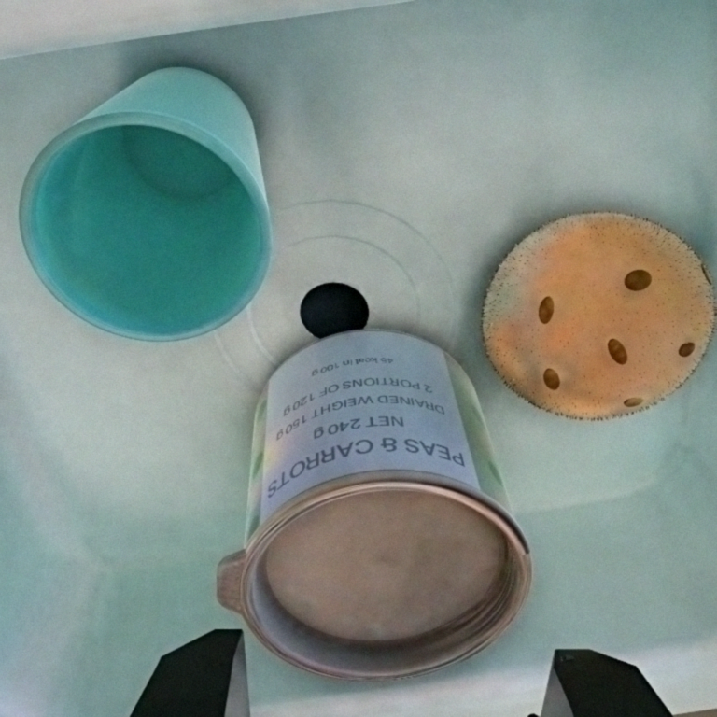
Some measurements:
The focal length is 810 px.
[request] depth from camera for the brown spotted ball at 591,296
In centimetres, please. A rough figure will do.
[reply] 18 centimetres.
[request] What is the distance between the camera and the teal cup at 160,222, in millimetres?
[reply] 176 millimetres.
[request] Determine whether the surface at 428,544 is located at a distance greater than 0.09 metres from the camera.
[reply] Yes.
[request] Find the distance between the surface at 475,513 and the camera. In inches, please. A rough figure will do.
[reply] 7 inches.
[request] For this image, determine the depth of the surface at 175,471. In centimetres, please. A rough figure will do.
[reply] 24 centimetres.
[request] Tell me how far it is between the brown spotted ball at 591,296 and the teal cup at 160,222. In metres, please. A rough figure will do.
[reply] 0.10 metres.
